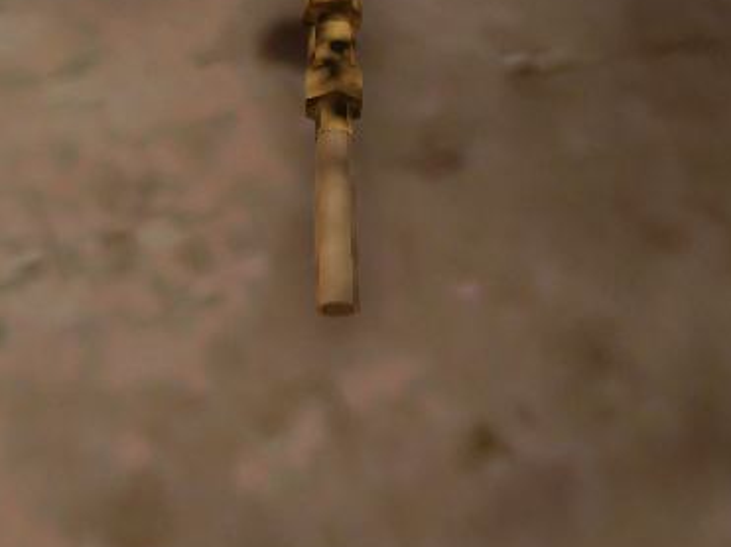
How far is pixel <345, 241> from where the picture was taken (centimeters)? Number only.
21.6
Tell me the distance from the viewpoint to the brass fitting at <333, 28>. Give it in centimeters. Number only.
23.9
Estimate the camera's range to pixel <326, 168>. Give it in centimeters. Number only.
22.4
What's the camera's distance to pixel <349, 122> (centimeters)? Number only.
23.2
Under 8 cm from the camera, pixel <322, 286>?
no
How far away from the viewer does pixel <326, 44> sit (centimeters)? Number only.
23.7
